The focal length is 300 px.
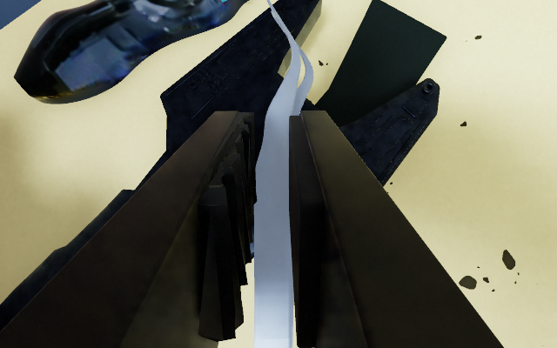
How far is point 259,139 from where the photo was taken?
4.91 inches

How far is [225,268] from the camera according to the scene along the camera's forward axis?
42 millimetres

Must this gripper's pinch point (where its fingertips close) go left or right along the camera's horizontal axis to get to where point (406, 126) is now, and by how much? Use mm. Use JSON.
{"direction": "right", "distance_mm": 54}

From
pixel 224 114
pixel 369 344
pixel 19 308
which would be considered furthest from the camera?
pixel 19 308

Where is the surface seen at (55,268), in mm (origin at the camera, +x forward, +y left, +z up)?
(130, 96, -41)

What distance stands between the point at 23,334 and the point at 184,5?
0.570ft

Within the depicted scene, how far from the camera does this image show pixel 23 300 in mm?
128

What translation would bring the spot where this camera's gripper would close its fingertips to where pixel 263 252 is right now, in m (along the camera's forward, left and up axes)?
(0.000, 0.002, -0.025)

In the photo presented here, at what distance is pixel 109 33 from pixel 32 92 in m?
0.052

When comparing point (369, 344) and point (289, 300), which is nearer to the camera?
point (369, 344)

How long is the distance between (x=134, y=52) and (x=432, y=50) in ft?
0.513

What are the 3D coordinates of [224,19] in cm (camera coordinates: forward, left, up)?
(17.2, 3.1, 8.8)

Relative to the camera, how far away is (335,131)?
0.198 ft

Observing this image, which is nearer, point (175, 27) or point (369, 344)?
point (369, 344)

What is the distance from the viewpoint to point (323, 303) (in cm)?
3.9

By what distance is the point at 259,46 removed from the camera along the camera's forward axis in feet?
0.439

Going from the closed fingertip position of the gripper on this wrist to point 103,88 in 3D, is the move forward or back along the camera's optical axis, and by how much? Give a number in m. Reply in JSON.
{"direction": "forward", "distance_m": 0.079}

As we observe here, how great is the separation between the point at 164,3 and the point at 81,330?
0.177m

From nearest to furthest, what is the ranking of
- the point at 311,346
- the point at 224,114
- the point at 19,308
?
the point at 311,346 → the point at 224,114 → the point at 19,308

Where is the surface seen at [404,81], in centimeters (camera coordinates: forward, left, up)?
(15.4, -6.5, 4.8)

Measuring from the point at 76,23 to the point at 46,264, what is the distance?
0.115m

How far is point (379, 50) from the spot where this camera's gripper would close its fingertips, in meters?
0.112

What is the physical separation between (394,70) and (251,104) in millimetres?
81

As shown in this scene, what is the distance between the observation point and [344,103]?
0.156 metres

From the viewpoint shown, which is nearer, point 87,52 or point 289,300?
point 289,300

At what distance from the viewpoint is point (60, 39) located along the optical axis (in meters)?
0.148

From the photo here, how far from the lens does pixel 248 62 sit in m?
0.133
